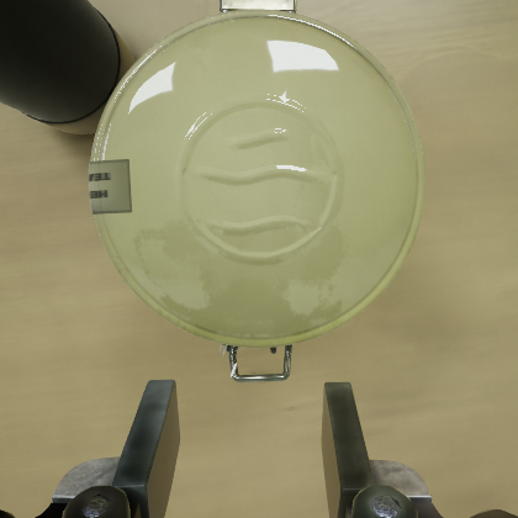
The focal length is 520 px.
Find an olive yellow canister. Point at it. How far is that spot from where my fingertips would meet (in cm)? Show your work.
Where the fingertips would meet: at (249, 407), depth ~ 14.4 cm
Olive yellow canister: at (270, 206), depth ~ 14.0 cm
Ahead = object depth - fingertip depth = 14.0 - 14.4 = -0.4 cm
Right of the fingertips ~ 0.6 cm
Down from the fingertips ~ -5.5 cm
Straight-line distance = sqrt(ahead**2 + right**2 + down**2) = sqrt((-0.4)**2 + 0.6**2 + (-5.5)**2) = 5.5 cm
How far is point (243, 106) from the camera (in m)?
0.138
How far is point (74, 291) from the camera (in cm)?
31.3
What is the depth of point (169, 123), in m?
0.139
